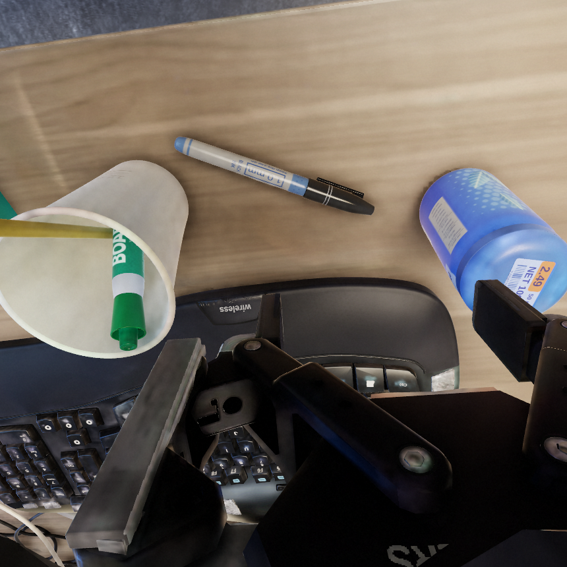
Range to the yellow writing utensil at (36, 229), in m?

Roughly 0.175 meters.

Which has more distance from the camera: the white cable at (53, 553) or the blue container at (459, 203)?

The white cable.

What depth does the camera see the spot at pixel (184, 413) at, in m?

Roughly 0.097 meters.

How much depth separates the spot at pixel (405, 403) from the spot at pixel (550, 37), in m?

Roughly 0.132 meters.

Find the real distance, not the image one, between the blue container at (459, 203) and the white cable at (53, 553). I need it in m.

Roughly 0.646 meters.

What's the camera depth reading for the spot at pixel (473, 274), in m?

Roughly 0.205 meters.

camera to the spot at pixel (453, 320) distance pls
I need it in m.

Roughly 0.348 meters.

